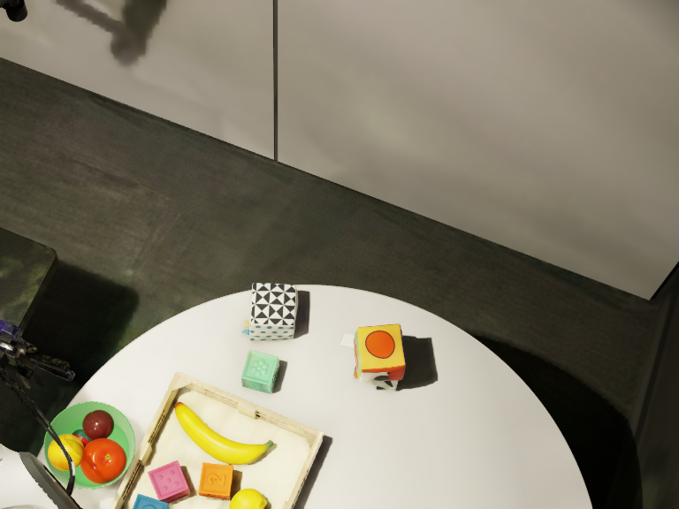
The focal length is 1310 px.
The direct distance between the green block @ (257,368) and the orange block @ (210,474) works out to 0.2 m.
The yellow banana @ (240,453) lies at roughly 2.3 m from the camera.
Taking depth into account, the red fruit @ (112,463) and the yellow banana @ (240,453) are 0.2 m apart.
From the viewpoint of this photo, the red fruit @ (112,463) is 2.2 m away.
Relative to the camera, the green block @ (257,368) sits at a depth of 2.3 m.
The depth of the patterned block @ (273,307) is 2.3 m.
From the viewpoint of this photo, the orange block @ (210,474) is 2.2 m away.
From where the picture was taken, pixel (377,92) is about 2.8 m away.
